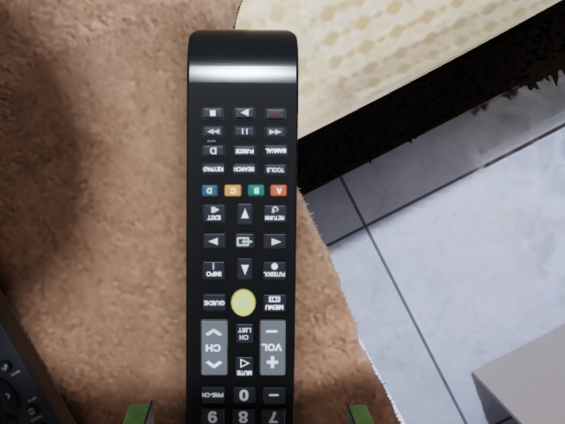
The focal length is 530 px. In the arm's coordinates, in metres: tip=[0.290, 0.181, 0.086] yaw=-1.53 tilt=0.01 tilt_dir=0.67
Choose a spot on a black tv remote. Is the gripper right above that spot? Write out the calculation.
Black tv remote: at (251, 192)
Spot straight below the gripper: (248, 386)
Error right in the picture ≈ 0.001 m
Error up in the picture ≈ 0.082 m
Picture right, in the arm's axes = (cos(yaw), sin(yaw)) = (cos(-1.53), sin(-1.53)) = (0.041, -0.999)
Picture up, in the arm's axes = (-sin(yaw), cos(yaw)) = (0.999, 0.041)
Move = error right · picture right + error up · picture up = 0.001 · (0.041, -0.999) + 0.082 · (0.999, 0.041) = (0.082, 0.002) m
Target = tip + move = (0.290, 0.181) + (0.082, 0.002) = (0.372, 0.183) m
Distance to move = √(0.082² + 0.002²) = 0.082 m
Lined up (within 0.02 m)? 0.082 ≥ 0.02, so no
